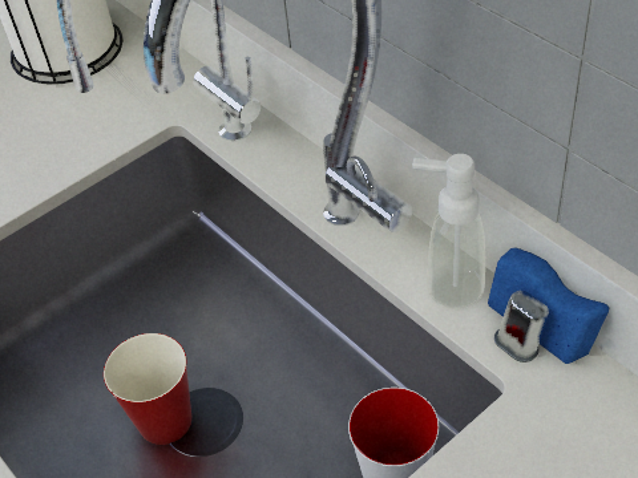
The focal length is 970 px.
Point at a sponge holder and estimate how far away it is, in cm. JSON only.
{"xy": [532, 321], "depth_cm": 92.3}
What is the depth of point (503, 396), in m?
0.927
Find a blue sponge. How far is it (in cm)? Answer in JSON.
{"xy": [516, 266], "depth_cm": 94.5}
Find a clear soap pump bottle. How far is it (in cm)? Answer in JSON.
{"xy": [455, 282], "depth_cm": 96.6}
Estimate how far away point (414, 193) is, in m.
1.065
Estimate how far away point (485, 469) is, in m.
0.877
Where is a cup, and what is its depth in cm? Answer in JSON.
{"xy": [145, 373], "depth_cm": 110.8}
